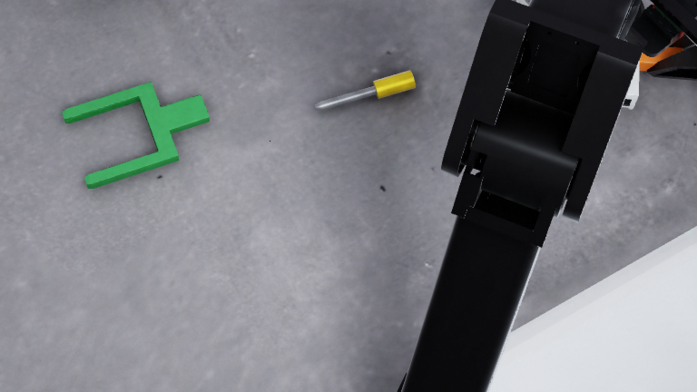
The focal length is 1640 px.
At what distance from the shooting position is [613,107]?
889mm

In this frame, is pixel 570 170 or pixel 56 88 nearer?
pixel 570 170

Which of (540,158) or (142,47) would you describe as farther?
(142,47)

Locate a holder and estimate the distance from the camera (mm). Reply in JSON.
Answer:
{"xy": [186, 112], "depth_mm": 1321}

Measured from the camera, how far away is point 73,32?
1.359 metres

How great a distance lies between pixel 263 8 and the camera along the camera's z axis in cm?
137.1

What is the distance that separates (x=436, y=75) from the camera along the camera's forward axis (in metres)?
1.350

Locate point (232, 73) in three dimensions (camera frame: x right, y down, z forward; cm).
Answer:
(-9.5, -10.1, 134.7)

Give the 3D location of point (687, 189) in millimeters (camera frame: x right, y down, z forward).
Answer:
(272, -5, 1315)

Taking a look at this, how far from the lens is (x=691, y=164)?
4.342ft

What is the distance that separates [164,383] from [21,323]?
0.121 metres

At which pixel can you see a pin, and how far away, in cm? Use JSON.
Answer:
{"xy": [400, 83], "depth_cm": 133.0}

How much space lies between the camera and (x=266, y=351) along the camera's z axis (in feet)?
4.117

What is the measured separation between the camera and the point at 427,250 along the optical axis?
4.231 feet

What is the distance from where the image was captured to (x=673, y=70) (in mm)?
1326

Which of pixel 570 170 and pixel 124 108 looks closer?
pixel 570 170

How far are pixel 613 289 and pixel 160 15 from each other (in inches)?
17.16

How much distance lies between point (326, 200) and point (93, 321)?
20.6 cm

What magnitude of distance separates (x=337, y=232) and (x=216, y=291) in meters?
0.106
